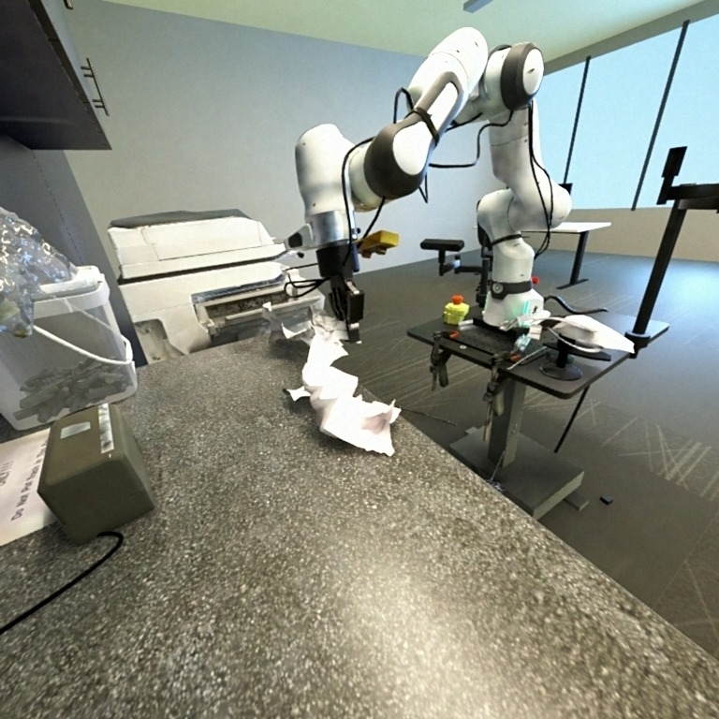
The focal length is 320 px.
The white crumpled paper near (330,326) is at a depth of 599 millimetres.
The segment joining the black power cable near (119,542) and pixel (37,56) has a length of 999 millimetres.
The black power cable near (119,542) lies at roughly 358 millimetres from the camera.
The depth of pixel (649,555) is 1109 millimetres.
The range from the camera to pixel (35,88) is 827 millimetres.
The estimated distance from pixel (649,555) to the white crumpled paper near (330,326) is 1404 millimetres.
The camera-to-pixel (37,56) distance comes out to 674 millimetres.
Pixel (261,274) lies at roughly 1187 millimetres from the camera.
